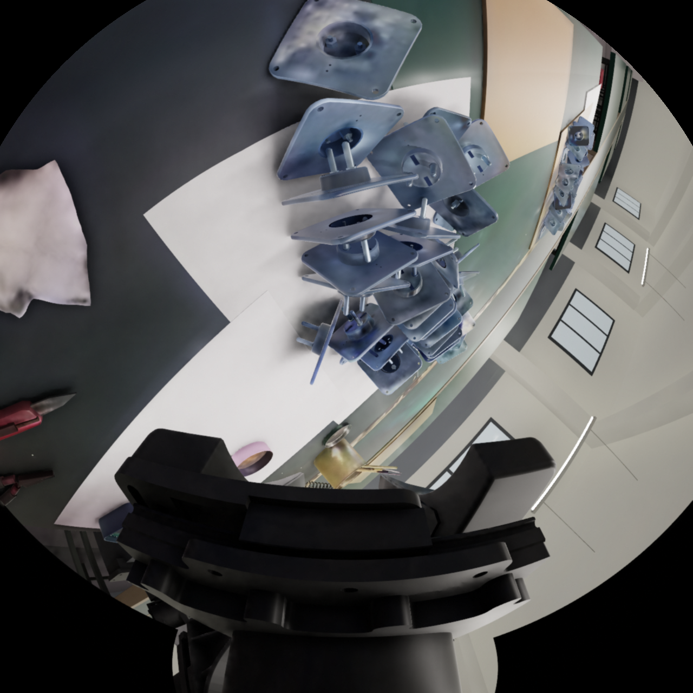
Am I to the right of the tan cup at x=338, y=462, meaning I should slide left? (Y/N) Y
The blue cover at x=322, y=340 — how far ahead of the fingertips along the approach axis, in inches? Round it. Around 4 in to go.
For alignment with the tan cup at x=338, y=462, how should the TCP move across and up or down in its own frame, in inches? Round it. Aligning the claw with the tan cup at x=338, y=462 in the tool frame takes 1 in to the left and 11 in down.
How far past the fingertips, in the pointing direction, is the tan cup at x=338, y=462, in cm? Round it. The tan cup at x=338, y=462: 27 cm.
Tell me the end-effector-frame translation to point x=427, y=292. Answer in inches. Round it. In the tool frame, the offset from the fingertips to point x=427, y=292 is 3 in to the right, 3 in up and 5 in forward.
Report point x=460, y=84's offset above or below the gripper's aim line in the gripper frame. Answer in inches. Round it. The gripper's vertical error to point x=460, y=84, expressed in its own frame, is 12 in up.
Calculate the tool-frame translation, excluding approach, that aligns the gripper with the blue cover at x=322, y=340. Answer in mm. Shift 18 mm to the left and 45 mm up.
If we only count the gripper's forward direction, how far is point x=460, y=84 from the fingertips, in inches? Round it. 5 in.
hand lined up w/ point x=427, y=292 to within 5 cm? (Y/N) N
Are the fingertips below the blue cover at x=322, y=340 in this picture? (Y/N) Y.
